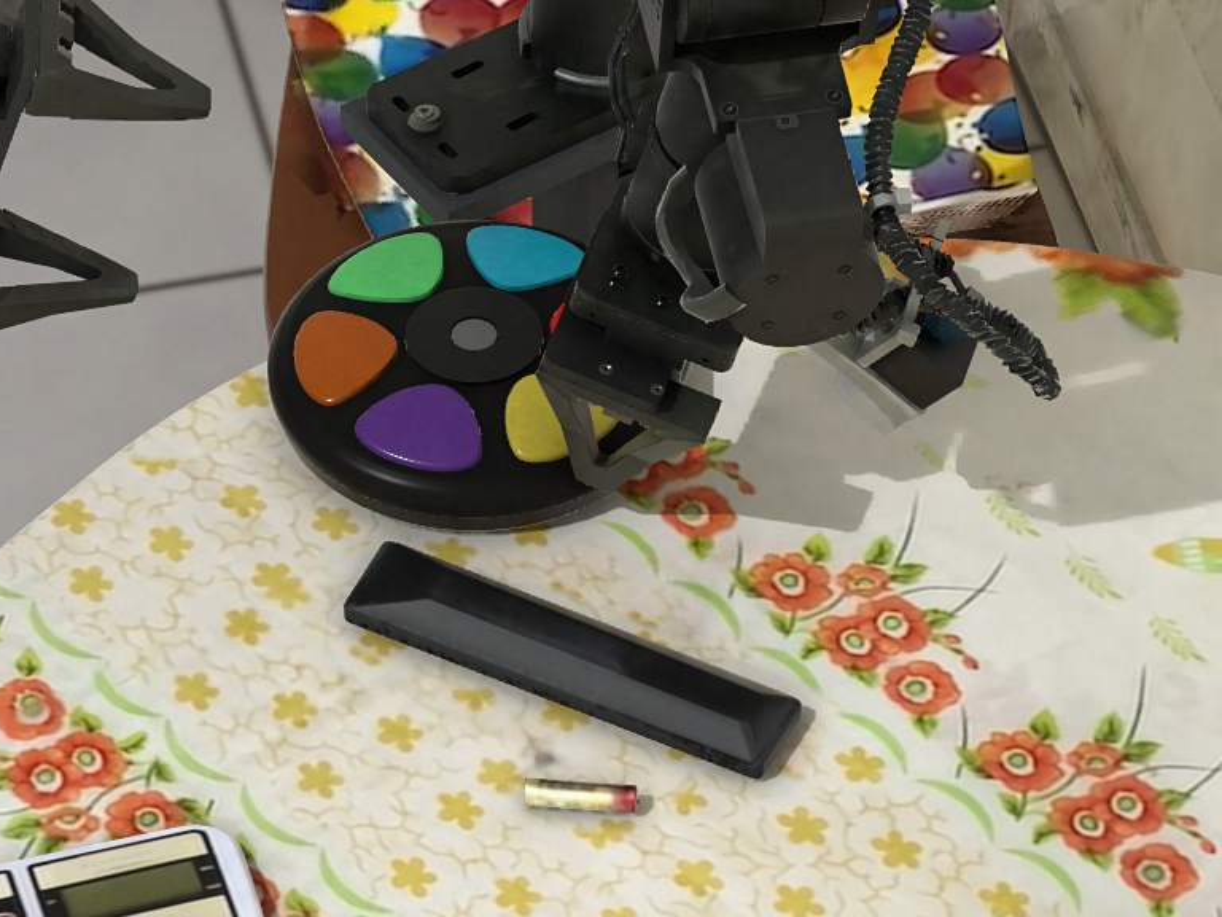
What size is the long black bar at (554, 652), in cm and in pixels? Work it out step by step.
True size ≈ 17.7 cm
Edge pixels: (361, 577), (784, 742)
Size in pixels = √((784 − 361)² + (742 − 577)²) = 454 px
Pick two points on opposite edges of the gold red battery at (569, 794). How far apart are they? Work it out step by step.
True size ≈ 4.2 cm
Edge pixels: (523, 791), (639, 799)
Size in pixels = √((639 − 523)² + (799 − 791)²) = 116 px
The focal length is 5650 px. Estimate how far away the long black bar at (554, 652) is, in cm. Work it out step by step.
Depth = focal length × true size / size in pixels = 5650 × 17.7 / 454 = 220.3 cm
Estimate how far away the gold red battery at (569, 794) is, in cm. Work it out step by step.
Depth = focal length × true size / size in pixels = 5650 × 4.2 / 116 = 204.6 cm
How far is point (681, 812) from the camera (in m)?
2.071
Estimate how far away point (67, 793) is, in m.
2.081
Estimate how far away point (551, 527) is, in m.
2.176
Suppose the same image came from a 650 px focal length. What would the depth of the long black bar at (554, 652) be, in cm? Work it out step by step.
Depth = focal length × true size / size in pixels = 650 × 17.7 / 454 = 25.3 cm
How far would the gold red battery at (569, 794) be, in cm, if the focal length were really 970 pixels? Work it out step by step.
Depth = focal length × true size / size in pixels = 970 × 4.2 / 116 = 35.1 cm
